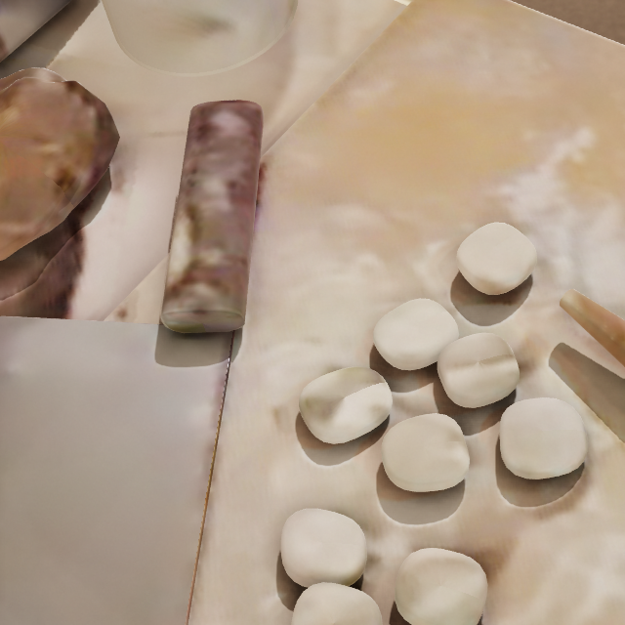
Prompt: What is the distance between the camera and the spot at (223, 427) in millimetres? Just the number.
Response: 434

Prompt: How far from the spot at (179, 385) is the spot at (26, 600) in millimetres? Just the number.
Response: 105

Prompt: What's the range from the camera to the spot at (564, 100) in millimetres? Just the number.
Response: 504

